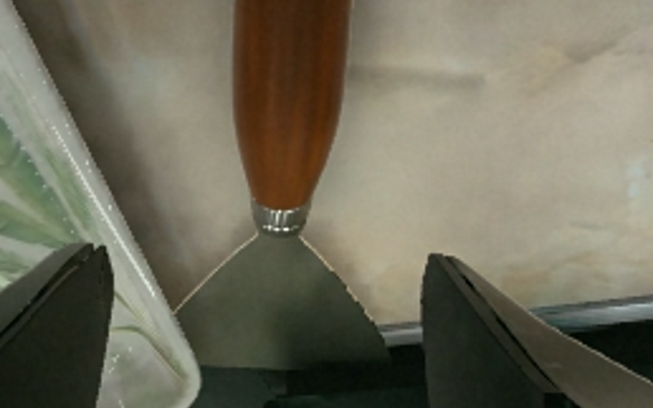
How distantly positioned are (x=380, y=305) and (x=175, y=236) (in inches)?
2.80

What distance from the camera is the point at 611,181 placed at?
0.21 metres

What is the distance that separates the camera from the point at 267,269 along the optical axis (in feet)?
0.74

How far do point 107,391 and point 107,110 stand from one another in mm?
135

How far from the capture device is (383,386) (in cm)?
27.8

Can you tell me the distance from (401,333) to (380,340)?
0.034ft

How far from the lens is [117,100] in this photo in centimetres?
18.5

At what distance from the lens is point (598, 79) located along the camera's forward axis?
0.18 meters

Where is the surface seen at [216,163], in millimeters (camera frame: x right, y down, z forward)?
(-28, -10, 203)

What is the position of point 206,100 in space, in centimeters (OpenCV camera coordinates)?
(-2.8, -2.4, 18.5)

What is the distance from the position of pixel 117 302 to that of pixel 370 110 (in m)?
0.11

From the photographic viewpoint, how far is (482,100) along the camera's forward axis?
0.19 m

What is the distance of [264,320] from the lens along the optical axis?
0.832 feet

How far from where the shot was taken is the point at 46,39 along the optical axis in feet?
0.56

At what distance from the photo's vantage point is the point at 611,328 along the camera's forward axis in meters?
0.28

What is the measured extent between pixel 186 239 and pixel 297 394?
86 millimetres

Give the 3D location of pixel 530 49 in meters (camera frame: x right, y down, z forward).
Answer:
(0.043, -0.033, 0.175)
